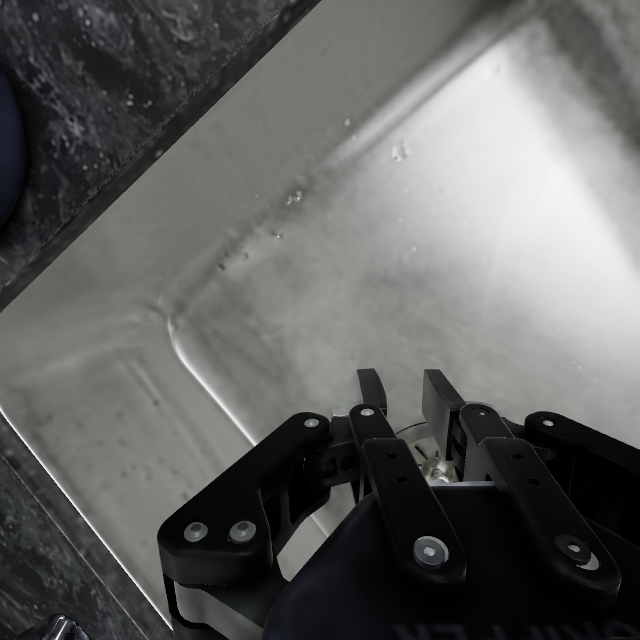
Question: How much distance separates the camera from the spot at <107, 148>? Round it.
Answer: Depth: 14 centimeters.

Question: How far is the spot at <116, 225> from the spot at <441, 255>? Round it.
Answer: That's roughly 20 centimeters.

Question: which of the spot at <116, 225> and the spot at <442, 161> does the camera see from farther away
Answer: The spot at <442, 161> lies farther out.

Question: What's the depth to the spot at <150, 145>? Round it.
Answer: Close to 14 centimeters.

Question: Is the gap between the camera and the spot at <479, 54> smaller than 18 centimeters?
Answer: No

